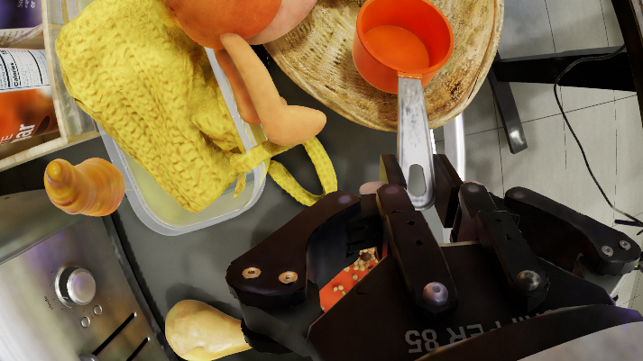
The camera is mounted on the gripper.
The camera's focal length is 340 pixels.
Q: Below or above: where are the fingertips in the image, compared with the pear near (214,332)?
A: above
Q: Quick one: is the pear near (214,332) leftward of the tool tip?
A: yes
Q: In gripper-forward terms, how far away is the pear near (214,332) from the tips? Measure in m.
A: 0.034
